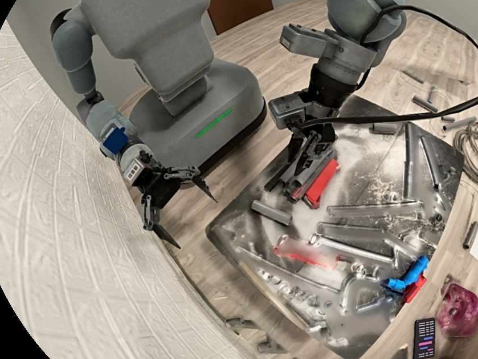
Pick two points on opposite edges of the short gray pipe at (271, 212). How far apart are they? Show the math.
Physical size: about 9.3 cm
Opposite edges: (251, 203), (291, 221)
Size in pixels = sqrt((291 - 251)^2 + (221 - 203)^2) = 44 px
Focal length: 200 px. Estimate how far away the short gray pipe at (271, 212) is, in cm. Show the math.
Distance from the camera = focal length * physical size / size in pixels = 200 * 9.3 / 44 = 42.3 cm
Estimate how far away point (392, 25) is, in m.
0.167
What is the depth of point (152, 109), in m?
0.779
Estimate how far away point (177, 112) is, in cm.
68.8
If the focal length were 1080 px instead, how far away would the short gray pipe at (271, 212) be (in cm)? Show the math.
Distance from the camera = focal length * physical size / size in pixels = 1080 * 9.3 / 44 = 228.3 cm
